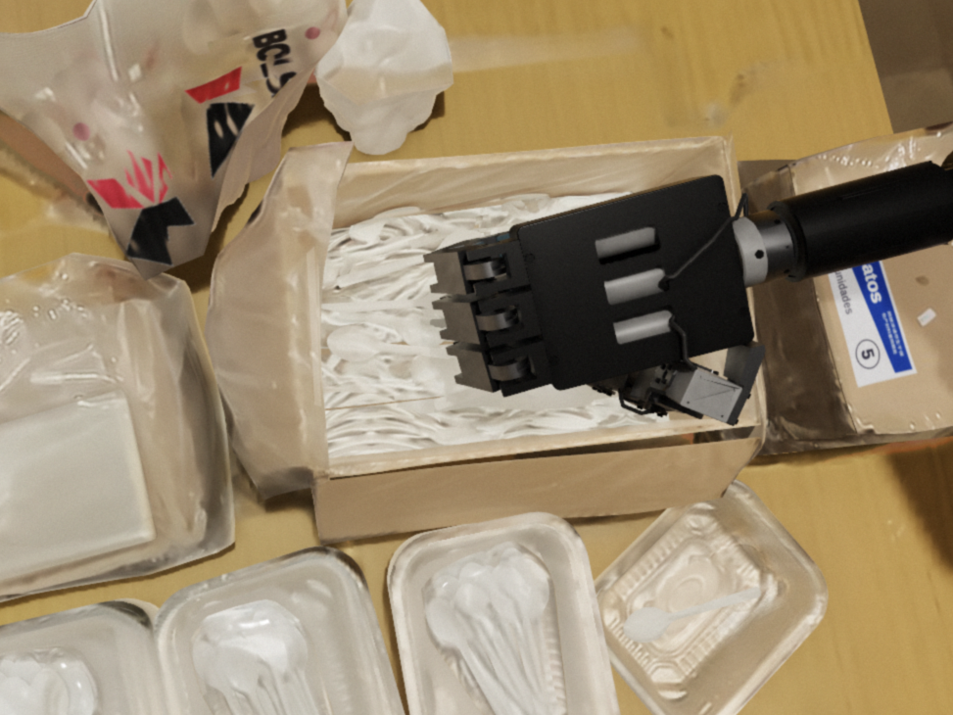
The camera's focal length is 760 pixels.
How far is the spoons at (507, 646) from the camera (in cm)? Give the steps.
Physical size ≈ 8.9 cm
Edge pixels: (440, 655), (560, 640)
Size in the image = √((560 − 440)² + (655 − 640)²) = 121 px
Distance = focal length × physical size / size in the image = 760 × 8.9 / 121 = 55.9 cm
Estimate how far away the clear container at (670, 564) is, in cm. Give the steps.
Physical size ≈ 18.2 cm
Edge pixels: (627, 684), (787, 529)
Size in the image = √((787 − 627)² + (684 − 529)²) = 223 px
Distance = focal length × physical size / size in the image = 760 × 18.2 / 223 = 62.0 cm
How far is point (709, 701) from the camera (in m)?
0.609
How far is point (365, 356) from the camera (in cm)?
59.3
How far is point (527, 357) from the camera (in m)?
0.457
